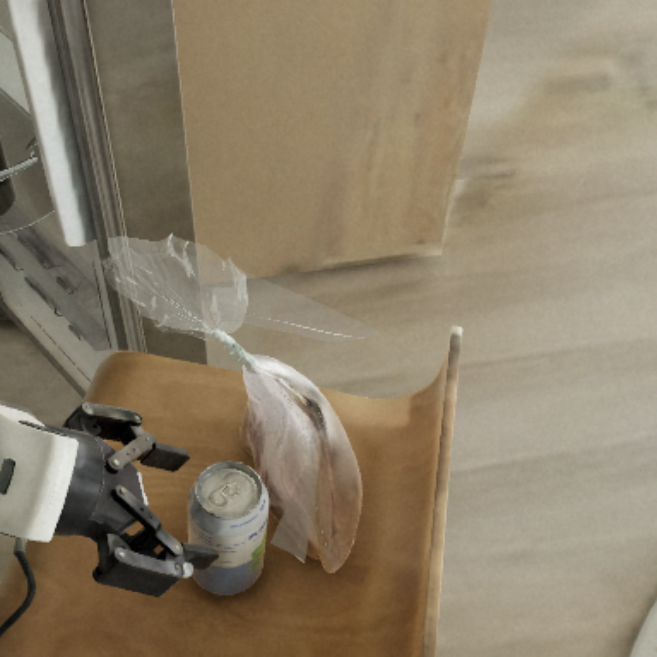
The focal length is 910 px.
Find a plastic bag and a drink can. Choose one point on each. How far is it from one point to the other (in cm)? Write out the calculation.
Plastic bag: at (325, 514), depth ≈ 77.9 cm
Drink can: at (230, 520), depth ≈ 71.3 cm
Offset across the image ≈ 7.6 cm
Depth offset = 77.9 − 71.3 = 6.6 cm
Distance = √(offset across the image² + depth offset²) = √(7.6² + 6.6²) = 10.1 cm
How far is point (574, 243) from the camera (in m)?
1.980
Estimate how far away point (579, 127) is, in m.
2.264
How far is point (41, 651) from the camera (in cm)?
74.7
